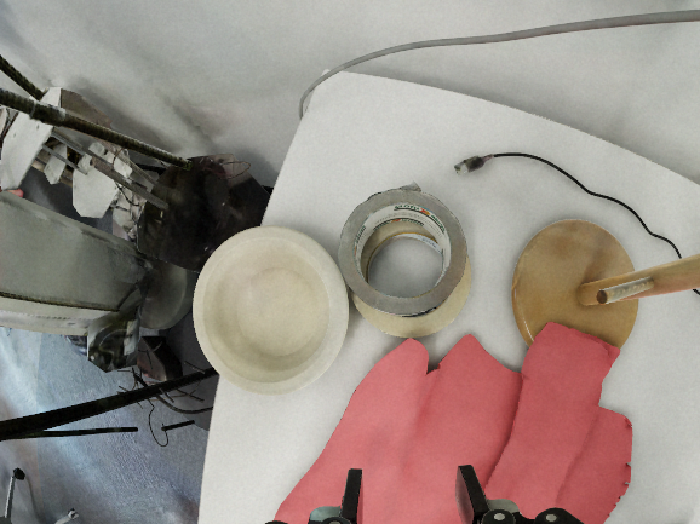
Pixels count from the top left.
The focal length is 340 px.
Forward distance along the approach axis, fingertips to the wooden mug tree seen at (584, 278) in centimetres?
=> 17.5 centimetres.
I need to center on the grey tape roll seen at (379, 212). Shift left or right?
=> Left.
Looking at the wrist camera feed, what's the up/down separation between the grey tape roll seen at (379, 212) and the gripper's pointing line in centimetres?
=> 14.7 centimetres up.
I want to know how far the cream bowl seen at (292, 292) is from the camera. (Unit: centimetres)
=> 32.9 centimetres.
